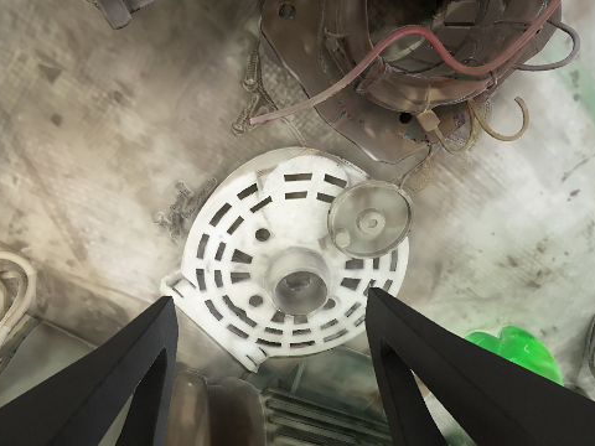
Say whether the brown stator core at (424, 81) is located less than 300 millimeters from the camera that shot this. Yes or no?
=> yes
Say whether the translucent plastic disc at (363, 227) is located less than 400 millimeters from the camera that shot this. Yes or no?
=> yes
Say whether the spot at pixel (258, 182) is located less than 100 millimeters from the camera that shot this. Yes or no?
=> no
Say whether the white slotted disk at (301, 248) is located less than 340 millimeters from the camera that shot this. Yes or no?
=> yes
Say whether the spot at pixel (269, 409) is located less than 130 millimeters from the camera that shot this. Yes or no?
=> no
